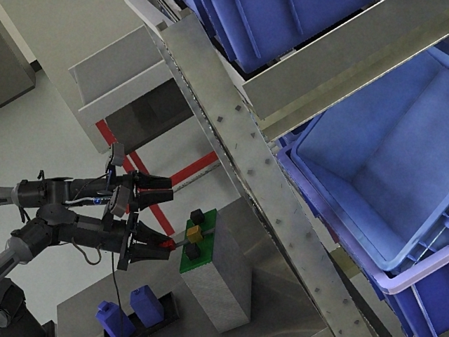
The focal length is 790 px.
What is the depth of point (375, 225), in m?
1.361
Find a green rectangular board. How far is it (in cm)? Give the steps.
Pixel: (190, 254)
Opposite edges: (193, 243), (202, 265)
Span in the image = sqrt((202 - 193)**2 + (265 - 243)**2) = 24 px
Real span ~ 4.6 cm
Depth = focal length * real span / span in the image = 790 * 4.6 / 24 = 151.4 cm
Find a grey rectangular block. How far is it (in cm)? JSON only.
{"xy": [217, 300], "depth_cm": 146.3}
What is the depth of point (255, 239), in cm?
171.9
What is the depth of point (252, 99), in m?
1.036
